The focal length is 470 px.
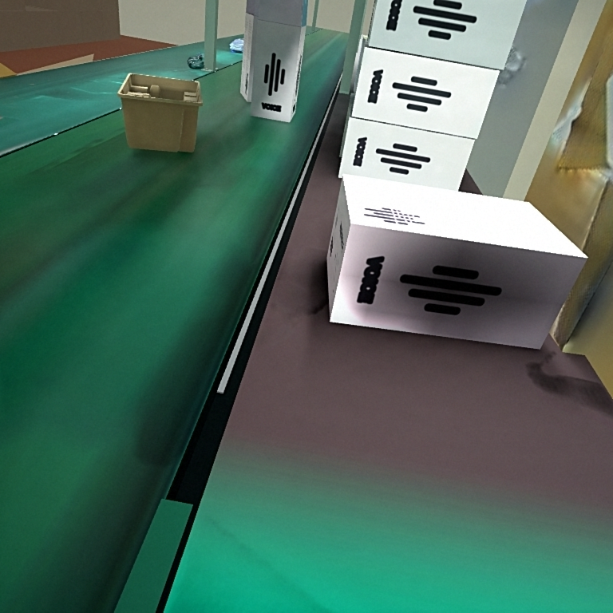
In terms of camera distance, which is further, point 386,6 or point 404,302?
point 386,6

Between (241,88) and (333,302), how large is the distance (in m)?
1.283

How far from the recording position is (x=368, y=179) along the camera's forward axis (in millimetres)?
545

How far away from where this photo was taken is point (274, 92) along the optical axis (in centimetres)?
124.6

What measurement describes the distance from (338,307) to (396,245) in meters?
0.086

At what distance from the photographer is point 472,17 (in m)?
0.743

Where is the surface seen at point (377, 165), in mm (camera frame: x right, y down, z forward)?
(131, -260, 877)

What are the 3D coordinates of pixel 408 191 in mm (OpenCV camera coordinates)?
(114, -129, 530)

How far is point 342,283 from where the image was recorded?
1.507 feet

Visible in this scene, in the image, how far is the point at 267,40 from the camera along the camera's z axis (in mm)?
1184

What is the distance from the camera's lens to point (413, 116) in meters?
0.825

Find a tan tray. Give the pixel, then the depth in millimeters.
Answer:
[170, 112], 830 millimeters

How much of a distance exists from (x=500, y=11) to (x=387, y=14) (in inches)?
6.80

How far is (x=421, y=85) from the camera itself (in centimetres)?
79.9

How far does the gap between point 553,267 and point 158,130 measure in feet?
2.274

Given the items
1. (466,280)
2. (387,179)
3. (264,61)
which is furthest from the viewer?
(264,61)

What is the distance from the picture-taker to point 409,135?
84.3cm

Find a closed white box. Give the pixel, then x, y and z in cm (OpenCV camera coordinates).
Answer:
(532,272), at (21.5, -3.2, 45.0)

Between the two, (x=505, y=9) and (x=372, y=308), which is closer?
(x=372, y=308)
